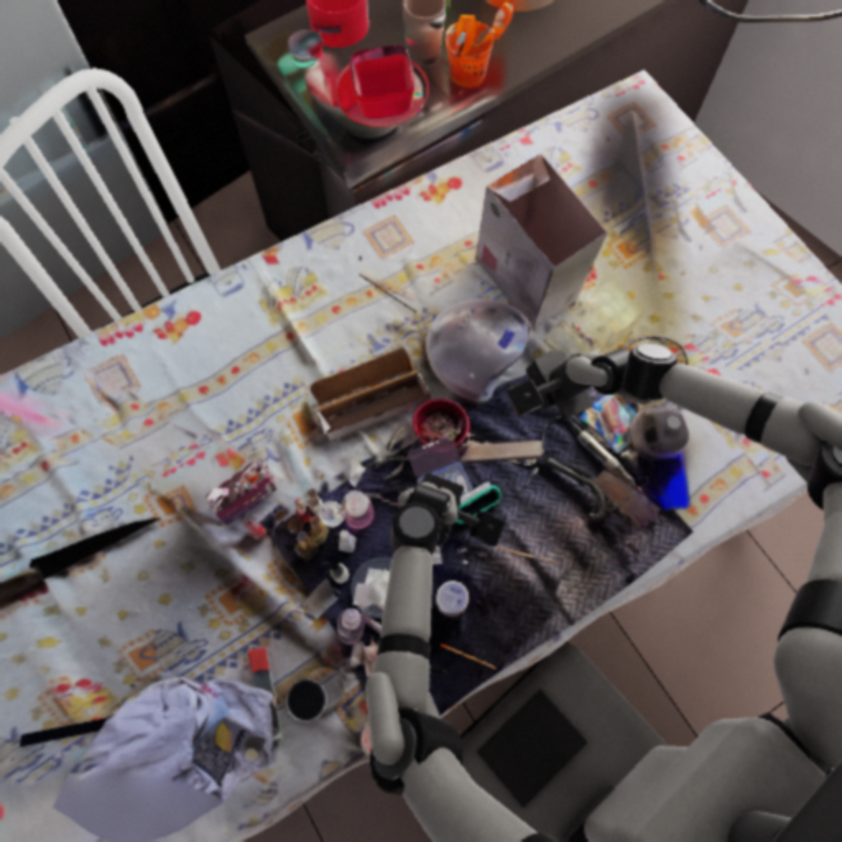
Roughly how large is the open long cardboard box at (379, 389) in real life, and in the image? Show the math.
Actual size ≈ 19.8 cm
Edge pixels: (317, 414), (419, 374)
Size in pixels = sqrt((419 - 317)^2 + (414 - 374)^2) = 110 px
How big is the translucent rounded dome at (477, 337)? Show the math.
Actual size ≈ 18.3 cm
Edge pixels: (444, 384), (503, 302)
Size in pixels = sqrt((503 - 444)^2 + (384 - 302)^2) = 101 px
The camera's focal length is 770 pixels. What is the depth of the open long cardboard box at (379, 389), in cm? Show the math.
Depth = focal length * actual size / size in pixels = 770 * 19.8 / 110 = 138.6 cm
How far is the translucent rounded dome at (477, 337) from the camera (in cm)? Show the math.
Depth = focal length * actual size / size in pixels = 770 * 18.3 / 101 = 139.5 cm
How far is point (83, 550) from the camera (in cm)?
129.9
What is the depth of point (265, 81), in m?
1.739
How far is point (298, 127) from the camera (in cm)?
172.8
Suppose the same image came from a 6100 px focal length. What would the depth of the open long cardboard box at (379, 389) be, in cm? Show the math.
Depth = focal length * actual size / size in pixels = 6100 * 19.8 / 110 = 1098.0 cm
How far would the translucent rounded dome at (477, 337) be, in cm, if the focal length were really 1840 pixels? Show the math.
Depth = focal length * actual size / size in pixels = 1840 * 18.3 / 101 = 333.4 cm
